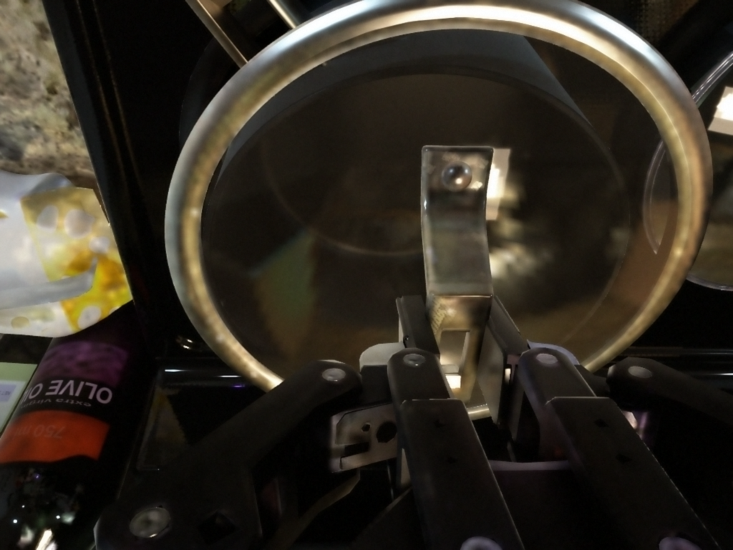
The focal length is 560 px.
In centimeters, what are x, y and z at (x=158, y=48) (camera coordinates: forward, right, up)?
(29.1, -10.8, 11.8)

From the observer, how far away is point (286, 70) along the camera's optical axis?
0.143 m

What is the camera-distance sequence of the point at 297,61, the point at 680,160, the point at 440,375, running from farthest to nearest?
1. the point at 680,160
2. the point at 297,61
3. the point at 440,375

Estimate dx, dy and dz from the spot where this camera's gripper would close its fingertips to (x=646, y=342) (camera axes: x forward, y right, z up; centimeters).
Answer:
(29.2, 20.8, -4.0)

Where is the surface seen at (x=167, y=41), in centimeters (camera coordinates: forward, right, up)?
(28.9, -10.3, 12.1)

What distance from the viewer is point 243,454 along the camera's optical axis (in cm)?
9.4

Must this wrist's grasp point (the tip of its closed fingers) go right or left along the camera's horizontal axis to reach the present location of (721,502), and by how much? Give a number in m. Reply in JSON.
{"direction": "right", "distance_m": 0.044}

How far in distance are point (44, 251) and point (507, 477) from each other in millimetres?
381

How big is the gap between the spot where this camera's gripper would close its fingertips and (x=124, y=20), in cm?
23.3

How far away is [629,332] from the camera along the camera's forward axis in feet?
0.686

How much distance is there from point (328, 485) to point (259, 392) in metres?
0.339

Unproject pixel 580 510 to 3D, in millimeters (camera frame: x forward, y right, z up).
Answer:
(86, 33, -36)

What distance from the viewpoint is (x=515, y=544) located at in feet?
0.235

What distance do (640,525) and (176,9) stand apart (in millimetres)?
294

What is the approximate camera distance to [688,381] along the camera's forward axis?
0.382 feet

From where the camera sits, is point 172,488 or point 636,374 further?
point 636,374

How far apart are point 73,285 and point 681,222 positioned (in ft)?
1.201

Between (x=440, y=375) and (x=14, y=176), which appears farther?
(x=14, y=176)

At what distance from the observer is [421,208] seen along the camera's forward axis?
0.157m

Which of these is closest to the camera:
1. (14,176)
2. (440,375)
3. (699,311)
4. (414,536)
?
(414,536)

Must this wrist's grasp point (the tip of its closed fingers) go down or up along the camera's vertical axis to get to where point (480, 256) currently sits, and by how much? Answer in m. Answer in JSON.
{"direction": "up", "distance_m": 0.021}

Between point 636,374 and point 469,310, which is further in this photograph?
point 469,310

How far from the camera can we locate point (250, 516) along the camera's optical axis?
3.18 inches

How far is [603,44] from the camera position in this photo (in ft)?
0.462

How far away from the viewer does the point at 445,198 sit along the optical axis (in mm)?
156

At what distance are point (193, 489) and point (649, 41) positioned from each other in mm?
318

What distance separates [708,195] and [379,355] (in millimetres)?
117
